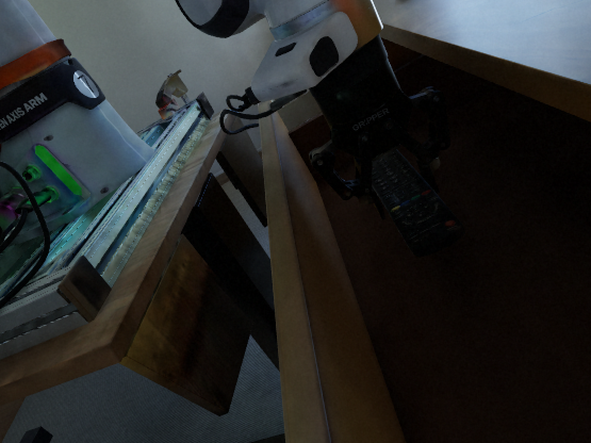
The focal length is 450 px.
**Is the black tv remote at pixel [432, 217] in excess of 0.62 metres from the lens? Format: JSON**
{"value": false}

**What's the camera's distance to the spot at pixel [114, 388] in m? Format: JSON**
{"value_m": 1.625}

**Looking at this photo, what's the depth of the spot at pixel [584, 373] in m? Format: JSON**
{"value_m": 0.329}

